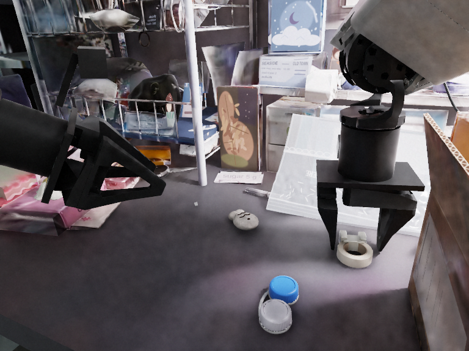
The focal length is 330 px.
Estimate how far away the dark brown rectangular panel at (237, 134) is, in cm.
61.3
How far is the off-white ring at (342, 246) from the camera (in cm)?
36.7
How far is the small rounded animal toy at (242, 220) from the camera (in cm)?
47.7
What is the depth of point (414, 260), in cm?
32.4
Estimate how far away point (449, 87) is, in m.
0.440
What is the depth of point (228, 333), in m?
0.304
